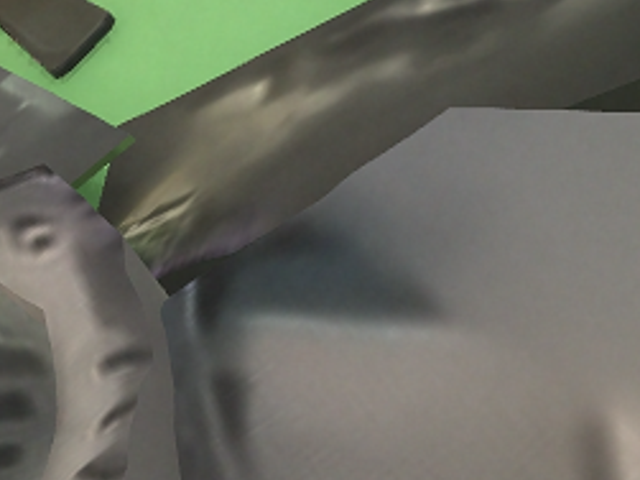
[request] Which is more close to camera, the large black keycap at (59, 26) or point (269, 164)?
[reply] Point (269, 164).
[request] Point (67, 215) farther than point (345, 379) by? Measure in centimeters.
[reply] About 2.0 cm.
[request] what depth is point (399, 90) at
Measure in centimeters.
[reply] About 11.0 cm.
[request] Camera-to-point (348, 432) range? Measure in centimeters.
[reply] About 7.4 cm.
